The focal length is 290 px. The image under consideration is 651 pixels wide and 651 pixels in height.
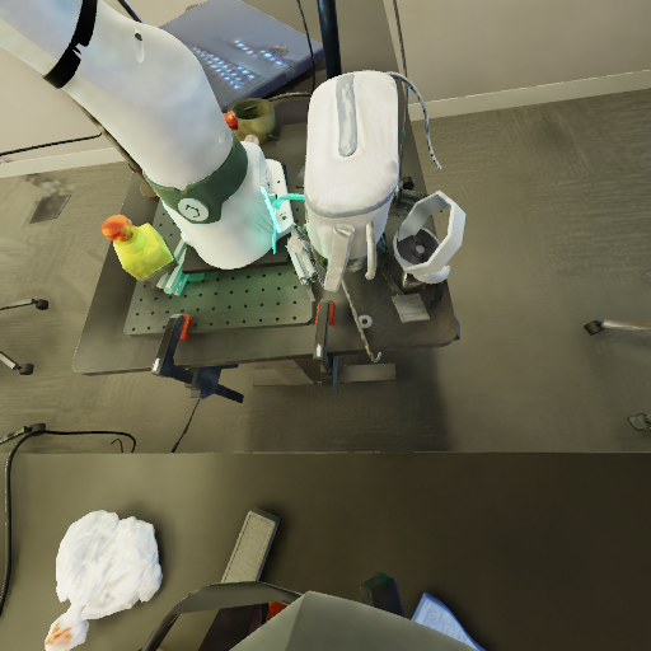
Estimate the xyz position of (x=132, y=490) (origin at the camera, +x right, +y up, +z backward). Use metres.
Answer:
(-0.357, -0.305, -0.530)

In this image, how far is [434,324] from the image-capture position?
405 millimetres

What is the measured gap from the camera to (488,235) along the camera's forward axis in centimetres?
147.3

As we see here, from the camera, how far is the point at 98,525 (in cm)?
46.8

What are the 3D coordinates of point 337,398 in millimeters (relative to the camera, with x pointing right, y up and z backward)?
(53, -322, -1261)

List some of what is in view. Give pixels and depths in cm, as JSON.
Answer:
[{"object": "yellow stop switch", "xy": [148, 249], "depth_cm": 41.4}, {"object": "grey long block", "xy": [257, 524], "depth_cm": 45.7}, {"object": "white ringed gadget", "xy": [426, 268], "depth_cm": 31.2}, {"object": "white rounded appliance", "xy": [346, 158], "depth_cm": 24.1}, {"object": "white knotted plastic bag", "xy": [103, 544], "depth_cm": 45.8}]

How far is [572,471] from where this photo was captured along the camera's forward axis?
17.87 inches

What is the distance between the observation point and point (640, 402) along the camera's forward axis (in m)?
1.10

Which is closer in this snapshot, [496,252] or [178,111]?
[178,111]

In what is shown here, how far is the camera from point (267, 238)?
42.9 cm

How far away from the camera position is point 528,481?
457 mm

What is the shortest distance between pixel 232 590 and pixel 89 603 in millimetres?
525

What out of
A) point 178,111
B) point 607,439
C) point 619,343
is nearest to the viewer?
point 178,111

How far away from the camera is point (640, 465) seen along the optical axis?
17.53 inches

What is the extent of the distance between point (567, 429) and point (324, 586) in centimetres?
114.7

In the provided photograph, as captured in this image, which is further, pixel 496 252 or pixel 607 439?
pixel 496 252

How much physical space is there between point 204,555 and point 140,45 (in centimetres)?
66.5

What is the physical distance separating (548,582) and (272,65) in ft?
3.56
